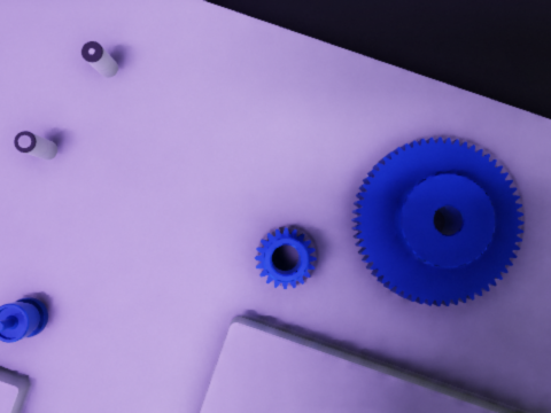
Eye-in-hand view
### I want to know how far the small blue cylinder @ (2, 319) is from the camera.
0.190 m

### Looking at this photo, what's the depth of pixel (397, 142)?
0.207 m

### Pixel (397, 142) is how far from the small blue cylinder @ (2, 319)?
0.159 m

